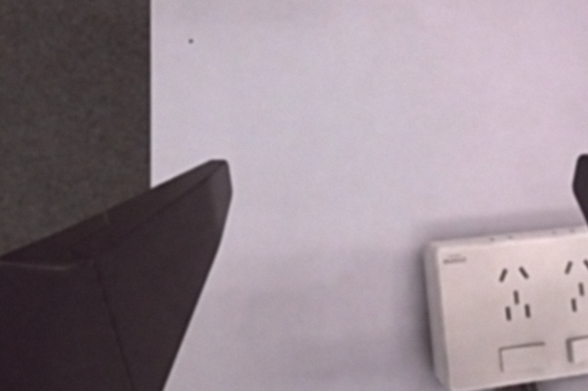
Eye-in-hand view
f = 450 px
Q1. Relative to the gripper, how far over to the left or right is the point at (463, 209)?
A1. Right: 62 millimeters.

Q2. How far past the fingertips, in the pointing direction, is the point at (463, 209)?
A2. 161 millimeters.

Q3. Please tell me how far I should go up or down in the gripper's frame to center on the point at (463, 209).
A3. Down: 114 millimeters.

